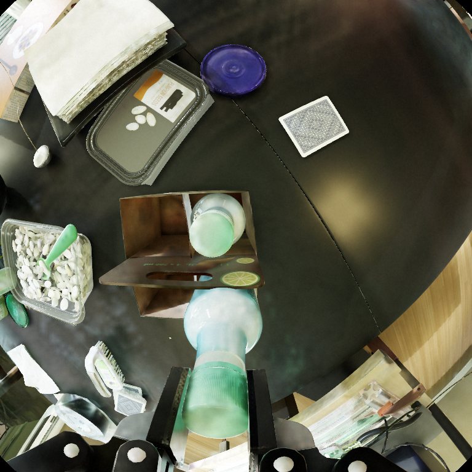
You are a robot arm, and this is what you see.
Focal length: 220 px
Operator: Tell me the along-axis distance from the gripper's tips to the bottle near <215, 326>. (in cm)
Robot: ~3 cm
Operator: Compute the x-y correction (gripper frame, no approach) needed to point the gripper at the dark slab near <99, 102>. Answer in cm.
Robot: left by 17 cm, up by 21 cm
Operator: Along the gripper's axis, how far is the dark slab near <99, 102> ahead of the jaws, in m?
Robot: ~0.17 m
